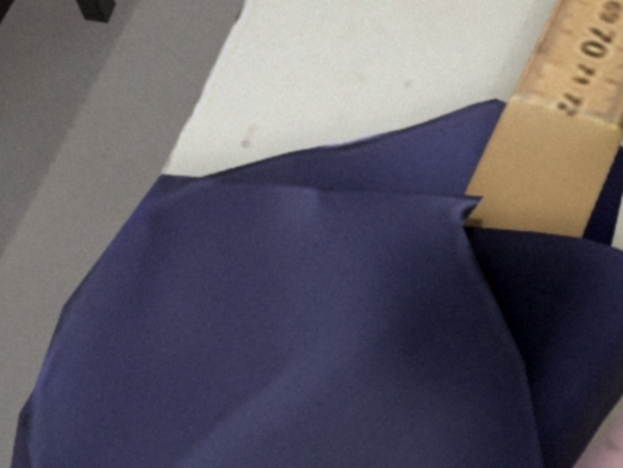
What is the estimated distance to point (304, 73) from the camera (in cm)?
20.3

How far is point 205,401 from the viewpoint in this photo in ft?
0.473

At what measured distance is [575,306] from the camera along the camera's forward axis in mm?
155

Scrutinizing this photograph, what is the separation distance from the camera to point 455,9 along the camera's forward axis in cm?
21.0

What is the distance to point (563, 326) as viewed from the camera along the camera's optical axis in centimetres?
15.2

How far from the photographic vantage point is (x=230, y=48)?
208 mm

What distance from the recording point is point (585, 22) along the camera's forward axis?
197 millimetres

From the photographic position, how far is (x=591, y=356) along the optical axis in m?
0.150

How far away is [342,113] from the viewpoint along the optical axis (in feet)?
0.645

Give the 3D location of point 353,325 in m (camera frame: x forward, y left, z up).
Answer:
(0.148, -0.008, -0.019)
